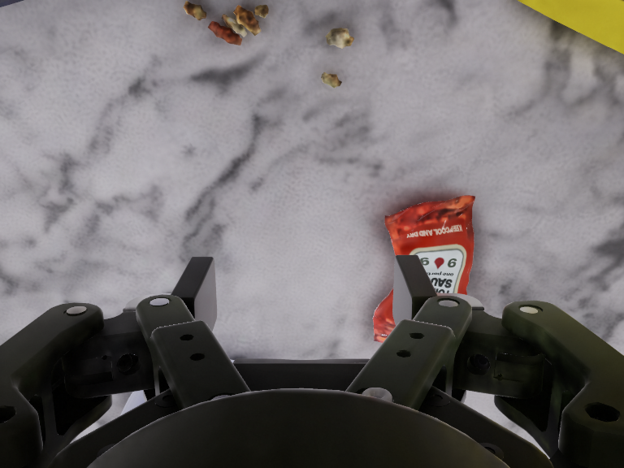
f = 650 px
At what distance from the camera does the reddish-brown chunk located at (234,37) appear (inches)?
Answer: 8.6 in
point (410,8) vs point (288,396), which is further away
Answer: Point (410,8)
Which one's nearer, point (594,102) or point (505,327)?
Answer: Point (505,327)
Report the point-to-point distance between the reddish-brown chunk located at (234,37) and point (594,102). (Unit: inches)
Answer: 5.2 in
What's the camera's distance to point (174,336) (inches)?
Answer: 5.3 in
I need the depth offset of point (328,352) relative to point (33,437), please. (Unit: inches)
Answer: 6.8 in
